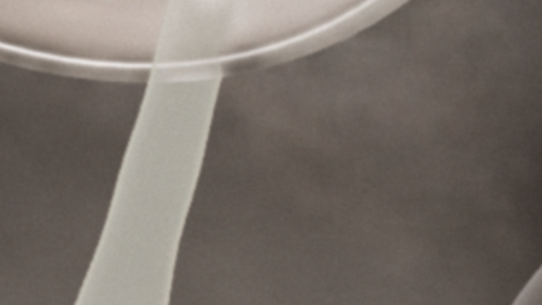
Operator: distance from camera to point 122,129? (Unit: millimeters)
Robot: Point 122,129 sits about 448 millimeters away.
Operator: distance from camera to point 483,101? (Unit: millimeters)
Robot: Point 483,101 sits about 417 millimeters away.
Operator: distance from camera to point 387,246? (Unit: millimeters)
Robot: Point 387,246 sits about 458 millimeters away.
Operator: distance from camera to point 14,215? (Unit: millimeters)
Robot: Point 14,215 sits about 478 millimeters away.
